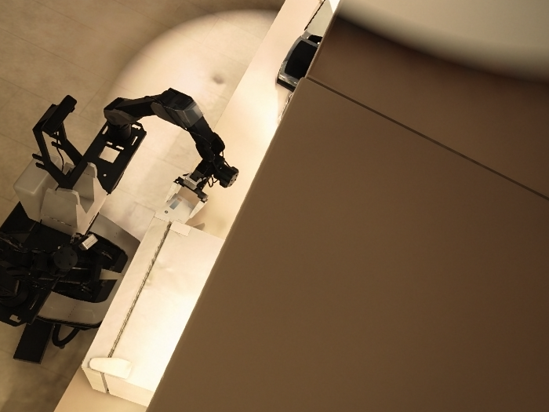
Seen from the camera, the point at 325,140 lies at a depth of 62.2 centimeters.
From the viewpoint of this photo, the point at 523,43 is 87.2 centimeters away.
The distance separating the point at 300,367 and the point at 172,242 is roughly 66.2 centimeters.
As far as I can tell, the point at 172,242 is 107.2 centimeters from the camera.
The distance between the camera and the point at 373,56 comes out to 72.7 centimeters.
